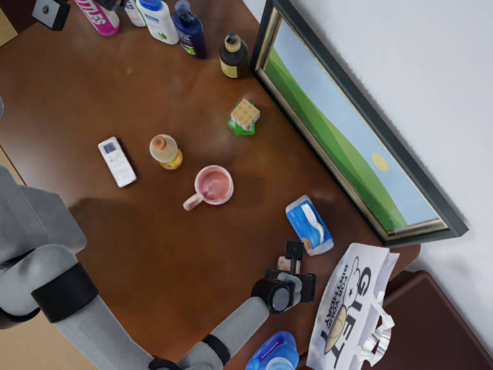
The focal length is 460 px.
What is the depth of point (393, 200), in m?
1.064
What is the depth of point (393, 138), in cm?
91.0
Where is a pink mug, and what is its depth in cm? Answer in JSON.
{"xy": [219, 179], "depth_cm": 124.6}
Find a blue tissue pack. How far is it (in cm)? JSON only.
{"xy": [316, 245], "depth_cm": 115.6}
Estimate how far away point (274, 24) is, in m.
1.042
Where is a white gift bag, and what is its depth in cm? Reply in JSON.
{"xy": [347, 310], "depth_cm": 101.6}
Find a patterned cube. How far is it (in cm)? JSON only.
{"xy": [248, 114], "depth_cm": 118.0}
